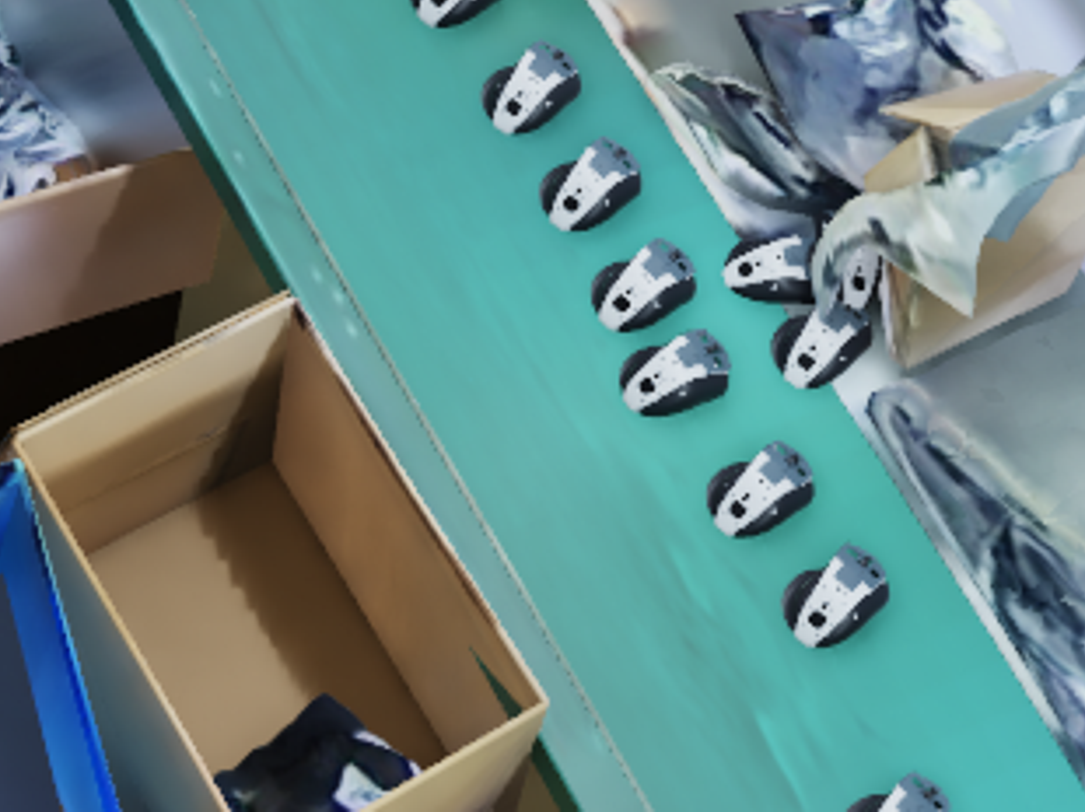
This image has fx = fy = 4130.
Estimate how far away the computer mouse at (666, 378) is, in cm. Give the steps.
Actual span ≈ 11.4 cm
Opposite edges: (623, 395), (727, 356)
Span in pixels = sqrt((727 - 623)^2 + (395 - 356)^2) = 111 px
Distance from the camera = focal length * actual span / span in pixels = 4130 * 11.4 / 111 = 424.2 cm
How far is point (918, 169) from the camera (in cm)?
398.3
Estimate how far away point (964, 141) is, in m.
3.972
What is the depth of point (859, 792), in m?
3.893
